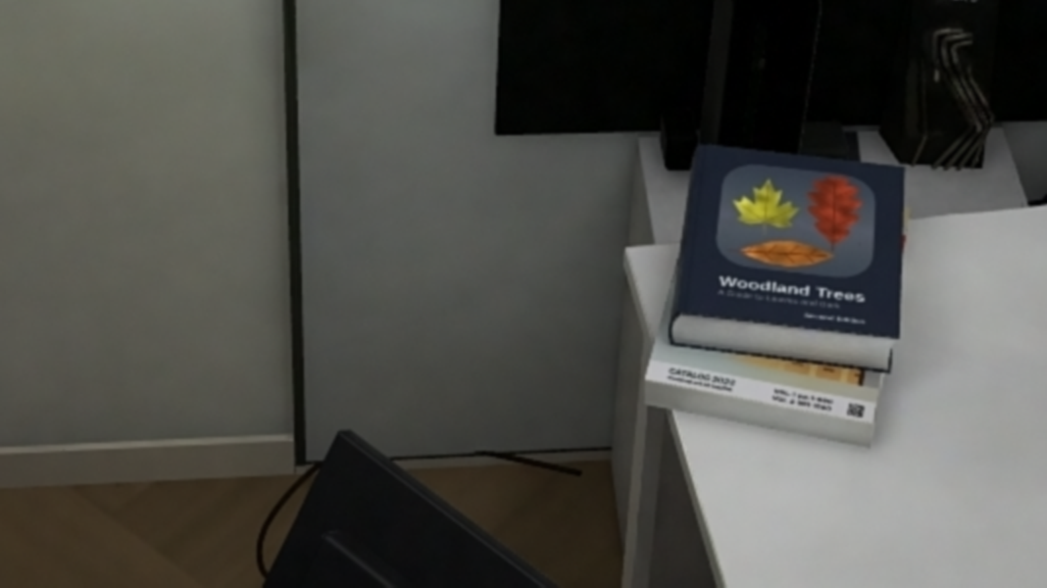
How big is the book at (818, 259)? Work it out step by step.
True size ≈ 20.8 cm
Endpoints: (680, 243), (901, 270)
Size in pixels = sqrt((901 - 680)^2 + (270 - 243)^2) = 223 px
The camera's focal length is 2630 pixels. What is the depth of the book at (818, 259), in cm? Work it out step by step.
Distance = focal length * true size / size in pixels = 2630 * 20.8 / 223 = 245.3 cm
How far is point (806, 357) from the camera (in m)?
2.418
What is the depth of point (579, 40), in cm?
287.8
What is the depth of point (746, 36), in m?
2.728
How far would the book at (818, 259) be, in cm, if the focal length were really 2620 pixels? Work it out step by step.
Distance = focal length * true size / size in pixels = 2620 * 20.8 / 223 = 244.4 cm
